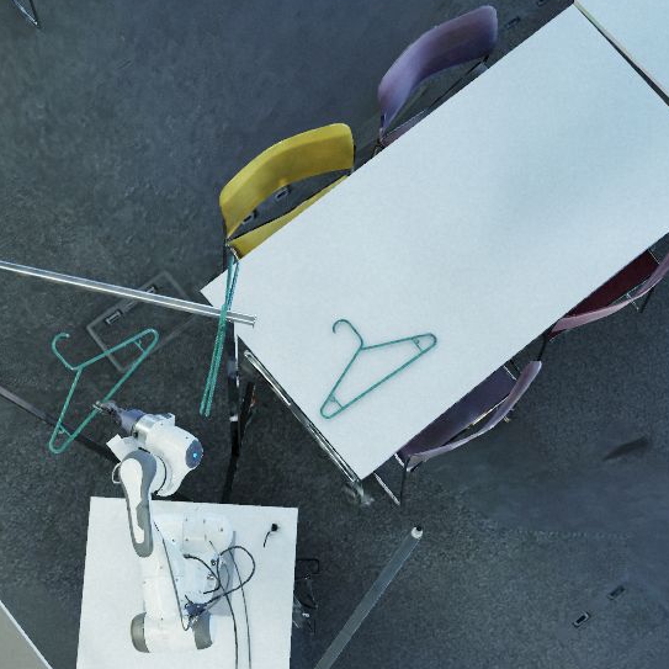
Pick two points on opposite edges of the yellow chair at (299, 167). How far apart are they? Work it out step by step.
Real size: about 49.6 cm
Edges: (223, 227), (350, 129)
Size in the image = sqrt((350 - 223)^2 + (227 - 129)^2) = 160 px
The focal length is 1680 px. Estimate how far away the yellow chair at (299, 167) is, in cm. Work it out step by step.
Depth = focal length * real size / size in the image = 1680 * 49.6 / 160 = 520.8 cm
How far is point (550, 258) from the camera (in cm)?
506.5
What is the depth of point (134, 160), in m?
5.88
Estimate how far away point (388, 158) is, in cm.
512.1
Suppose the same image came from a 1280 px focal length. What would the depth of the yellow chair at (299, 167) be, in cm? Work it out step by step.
Depth = focal length * real size / size in the image = 1280 * 49.6 / 160 = 396.8 cm
